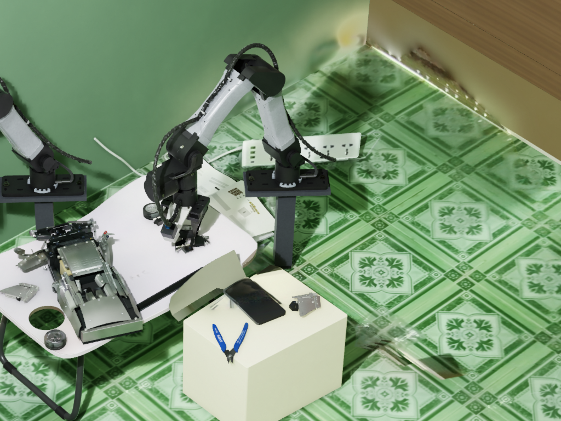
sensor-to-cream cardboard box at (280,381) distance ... 14.2 feet
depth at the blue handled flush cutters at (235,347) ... 14.0 feet
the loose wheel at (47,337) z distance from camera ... 13.8 feet
